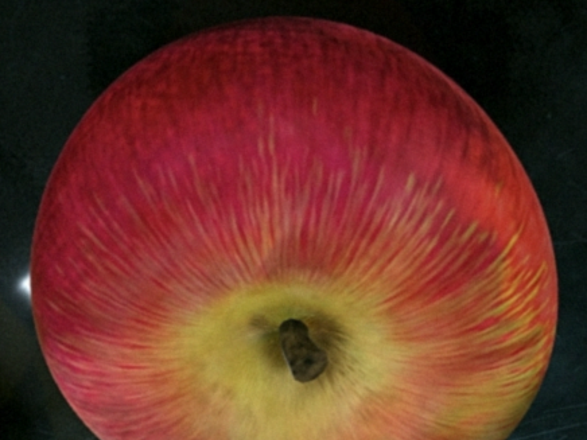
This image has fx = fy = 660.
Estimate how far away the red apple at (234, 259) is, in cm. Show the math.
Actual size ~ 6.1 cm
Opposite edges: (31, 259), (554, 259)
Size in pixels = 554 - 31 = 523 px
Distance from the camera = focal length * actual size / size in pixels = 660 * 6.1 / 523 = 7.7 cm
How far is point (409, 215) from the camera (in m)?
0.07
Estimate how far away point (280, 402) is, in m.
0.09
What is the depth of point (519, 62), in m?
0.13
